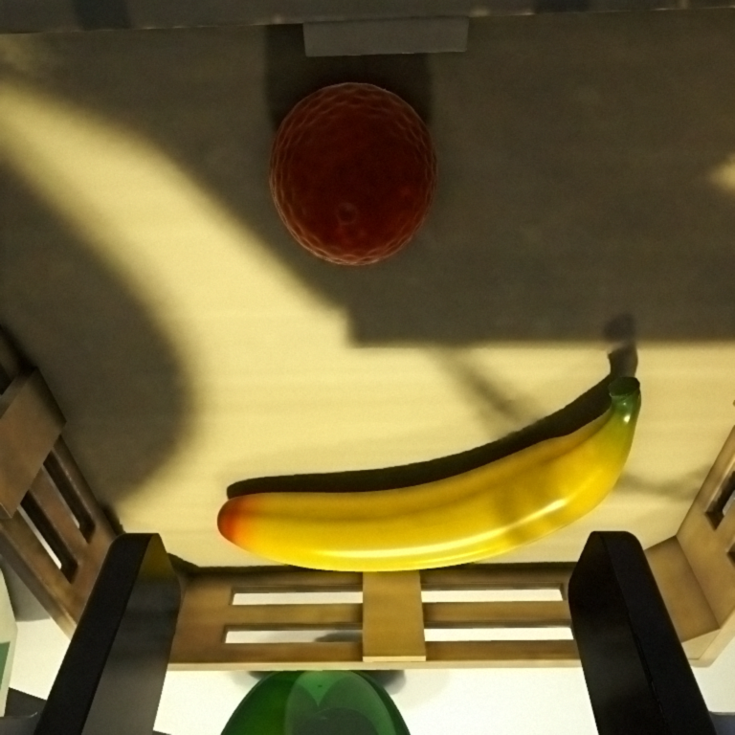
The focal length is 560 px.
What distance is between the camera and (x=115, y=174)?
0.168m

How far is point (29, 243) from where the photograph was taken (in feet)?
0.599

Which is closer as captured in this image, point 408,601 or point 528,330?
point 528,330

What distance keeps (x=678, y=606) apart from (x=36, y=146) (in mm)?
316

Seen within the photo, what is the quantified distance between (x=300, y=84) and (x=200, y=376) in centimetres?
11.4

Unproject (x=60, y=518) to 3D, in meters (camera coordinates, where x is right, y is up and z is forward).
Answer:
(-0.129, -0.063, 0.238)

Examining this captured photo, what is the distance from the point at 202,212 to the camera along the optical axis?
176 mm

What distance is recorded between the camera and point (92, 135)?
161 millimetres

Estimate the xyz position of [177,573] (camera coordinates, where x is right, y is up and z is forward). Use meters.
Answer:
(-0.102, -0.111, 0.303)

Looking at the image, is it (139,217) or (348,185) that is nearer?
(348,185)

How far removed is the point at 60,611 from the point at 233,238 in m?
0.179

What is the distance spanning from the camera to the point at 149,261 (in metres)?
0.186

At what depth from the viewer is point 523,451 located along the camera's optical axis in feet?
0.766

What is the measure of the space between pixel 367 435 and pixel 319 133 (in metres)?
0.139

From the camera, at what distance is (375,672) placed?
402 millimetres

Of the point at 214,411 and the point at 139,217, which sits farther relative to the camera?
the point at 214,411

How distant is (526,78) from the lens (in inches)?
5.94
